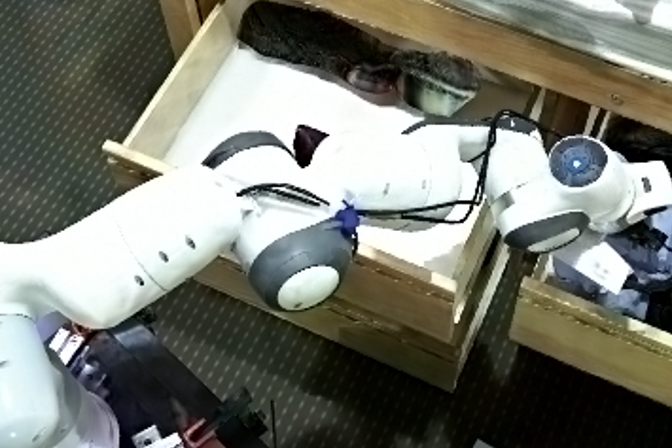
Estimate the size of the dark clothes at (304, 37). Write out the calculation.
Actual size: about 30.9 cm
Edges: (242, 15), (397, 70)
Apparent size = sqrt((397 - 242)^2 + (70 - 15)^2) = 164 px
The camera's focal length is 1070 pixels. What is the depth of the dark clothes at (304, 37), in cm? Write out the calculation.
Depth = focal length * actual size / apparent size = 1070 * 30.9 / 164 = 201.6 cm
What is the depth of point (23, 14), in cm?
284.8
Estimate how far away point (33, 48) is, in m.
2.780
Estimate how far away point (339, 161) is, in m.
1.143
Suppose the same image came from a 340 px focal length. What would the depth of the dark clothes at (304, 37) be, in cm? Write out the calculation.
Depth = focal length * actual size / apparent size = 340 * 30.9 / 164 = 64.1 cm
